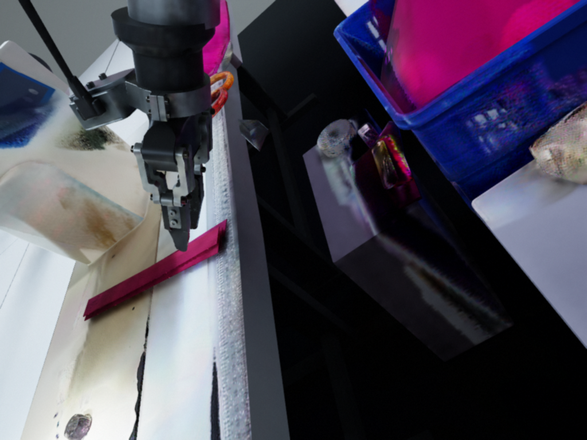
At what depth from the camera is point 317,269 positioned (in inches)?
52.18

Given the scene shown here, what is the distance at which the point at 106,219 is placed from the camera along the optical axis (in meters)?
0.564

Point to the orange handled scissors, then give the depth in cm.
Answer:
(222, 94), 63.2 cm

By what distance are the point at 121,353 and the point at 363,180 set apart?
530 mm

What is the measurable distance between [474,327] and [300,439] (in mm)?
528

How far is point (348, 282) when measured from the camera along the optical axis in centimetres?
136.4

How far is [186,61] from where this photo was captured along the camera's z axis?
0.316 meters

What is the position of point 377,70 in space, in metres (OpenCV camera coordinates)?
(0.182, -0.324, 0.994)

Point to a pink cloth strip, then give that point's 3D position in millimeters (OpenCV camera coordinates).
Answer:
(151, 275), at (-143, 56, 461)

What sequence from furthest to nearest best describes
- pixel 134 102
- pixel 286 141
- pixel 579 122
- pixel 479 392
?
pixel 286 141, pixel 479 392, pixel 579 122, pixel 134 102

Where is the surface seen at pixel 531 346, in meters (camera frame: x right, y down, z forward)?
(0.489, 0.261, 0.939)

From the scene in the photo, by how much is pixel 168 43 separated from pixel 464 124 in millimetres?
464

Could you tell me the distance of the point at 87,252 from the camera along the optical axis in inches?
23.49

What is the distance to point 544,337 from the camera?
93.4 cm

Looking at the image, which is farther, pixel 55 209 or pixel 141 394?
pixel 55 209

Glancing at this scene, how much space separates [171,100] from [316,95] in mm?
1948

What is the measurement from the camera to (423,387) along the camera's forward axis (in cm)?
103.5

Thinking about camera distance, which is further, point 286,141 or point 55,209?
point 286,141

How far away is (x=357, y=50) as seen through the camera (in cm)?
96.1
